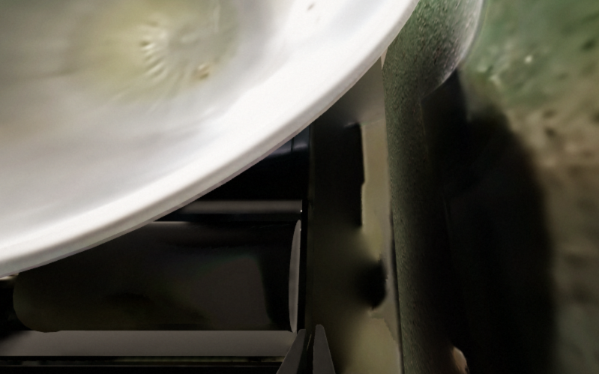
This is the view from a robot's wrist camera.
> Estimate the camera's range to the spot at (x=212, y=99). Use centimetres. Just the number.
15.7
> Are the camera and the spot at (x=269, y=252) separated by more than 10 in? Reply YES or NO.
NO
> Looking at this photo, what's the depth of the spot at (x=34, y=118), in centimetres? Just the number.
15.7
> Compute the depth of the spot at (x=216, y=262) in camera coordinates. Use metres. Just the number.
0.138
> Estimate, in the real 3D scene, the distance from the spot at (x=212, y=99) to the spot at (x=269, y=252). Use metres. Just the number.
0.104
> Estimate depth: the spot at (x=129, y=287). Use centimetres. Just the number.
14.1
